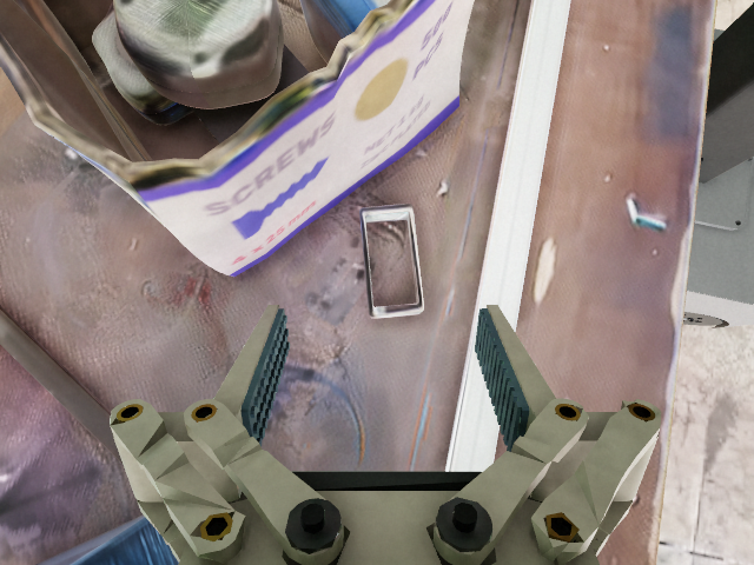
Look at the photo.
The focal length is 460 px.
Distance, please: fingertips to the spot at pixel (371, 154). About 7.8 cm.
The spot at pixel (85, 373): how far above or below the gripper axis, as the wrist camera sees it? 4.9 cm down.
Would the gripper still be short of the spot at pixel (7, 312) after advancing 7 cm in the direction it points? Answer yes or no. No.
